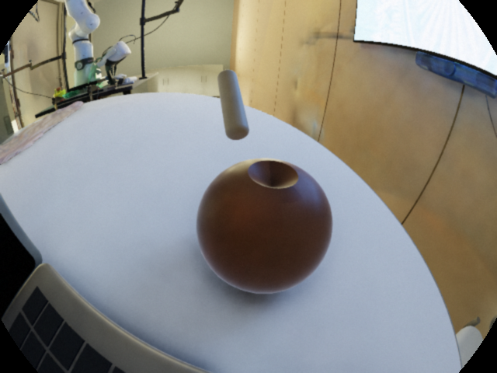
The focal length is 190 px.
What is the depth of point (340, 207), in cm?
14.7
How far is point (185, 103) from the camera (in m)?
0.403
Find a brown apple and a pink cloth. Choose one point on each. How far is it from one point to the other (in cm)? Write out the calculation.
Brown apple: pixel (238, 238), depth ≈ 6.1 cm
Pink cloth: pixel (59, 116), depth ≈ 40.1 cm
Gap in the image plane ≈ 68.7 cm
Depth gap = 40.1 − 6.1 = 34.0 cm
Distance = √(gap in the image plane² + depth gap²) = √(68.7² + 34.0²) = 76.7 cm
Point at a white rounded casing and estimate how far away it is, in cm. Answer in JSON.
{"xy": [117, 52], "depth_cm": 59.5}
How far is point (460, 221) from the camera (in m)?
0.451
